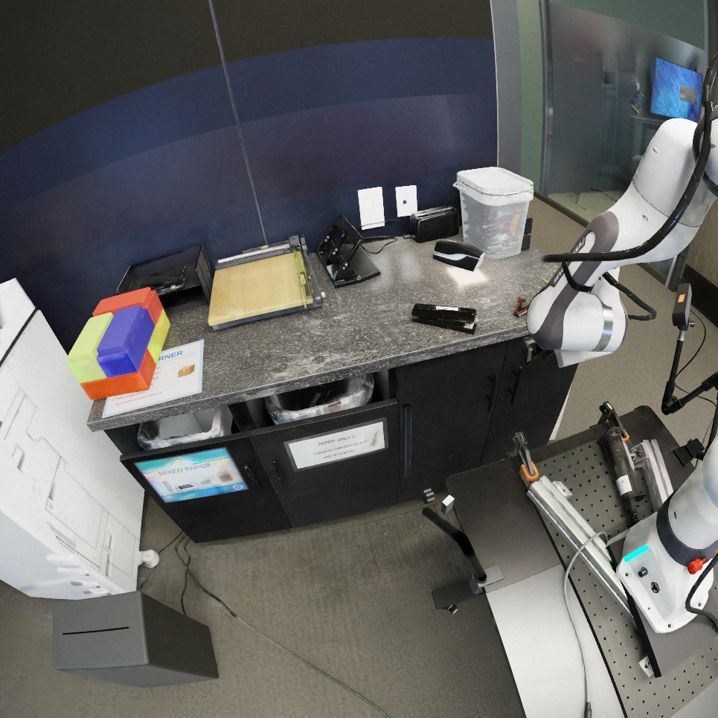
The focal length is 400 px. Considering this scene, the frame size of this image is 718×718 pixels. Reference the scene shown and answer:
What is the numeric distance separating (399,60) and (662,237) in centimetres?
108.0

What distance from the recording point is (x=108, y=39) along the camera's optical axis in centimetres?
73.4

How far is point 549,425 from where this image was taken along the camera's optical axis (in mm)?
1365

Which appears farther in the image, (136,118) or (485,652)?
(485,652)

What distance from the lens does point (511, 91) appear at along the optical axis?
1129 millimetres

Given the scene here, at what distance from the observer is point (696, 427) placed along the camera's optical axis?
159.0 centimetres

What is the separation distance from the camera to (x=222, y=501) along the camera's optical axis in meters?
1.201

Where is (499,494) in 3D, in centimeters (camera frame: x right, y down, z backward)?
(28.9, 27.3, -75.6)

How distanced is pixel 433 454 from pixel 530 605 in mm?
718

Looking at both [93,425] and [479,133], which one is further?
[479,133]

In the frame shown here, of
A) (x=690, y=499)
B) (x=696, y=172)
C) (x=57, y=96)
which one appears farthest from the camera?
(x=57, y=96)

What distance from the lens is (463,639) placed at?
3.683ft

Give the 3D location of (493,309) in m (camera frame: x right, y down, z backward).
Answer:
(0.364, -0.132, -1.040)

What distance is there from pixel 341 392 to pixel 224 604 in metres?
0.944

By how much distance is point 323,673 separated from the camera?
3.477ft

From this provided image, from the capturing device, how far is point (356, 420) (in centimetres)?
107.6

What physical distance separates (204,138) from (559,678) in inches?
61.12

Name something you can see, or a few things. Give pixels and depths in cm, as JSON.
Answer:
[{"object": "bin cabinet door", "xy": [215, 469], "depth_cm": 108.7}, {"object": "big blue brick", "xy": [114, 353], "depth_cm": 84.0}, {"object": "paper sheet", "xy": [180, 366], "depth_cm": 98.2}, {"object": "paper trimmer", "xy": [265, 295], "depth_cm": 110.2}, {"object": "big orange-red toy brick", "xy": [131, 384], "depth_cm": 90.2}, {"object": "big yellow brick", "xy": [86, 366], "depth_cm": 84.1}]
